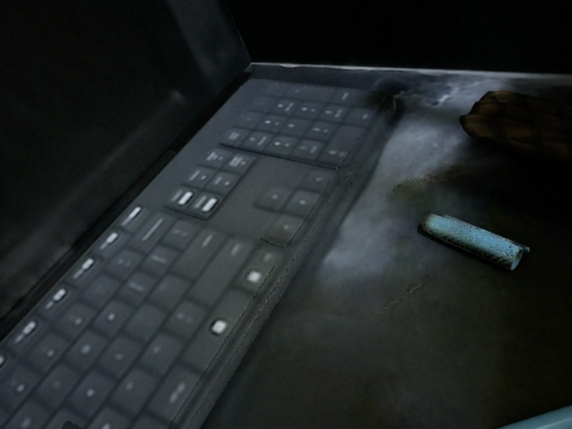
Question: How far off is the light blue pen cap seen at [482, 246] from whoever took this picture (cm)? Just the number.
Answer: 22.6

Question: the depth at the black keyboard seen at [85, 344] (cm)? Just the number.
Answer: 24.1

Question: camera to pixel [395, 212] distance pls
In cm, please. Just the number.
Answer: 26.9

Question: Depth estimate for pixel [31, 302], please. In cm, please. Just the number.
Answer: 28.6

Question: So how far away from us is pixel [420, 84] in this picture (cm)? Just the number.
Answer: 35.0

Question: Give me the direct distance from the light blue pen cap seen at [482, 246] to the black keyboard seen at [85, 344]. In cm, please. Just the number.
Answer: 20.7

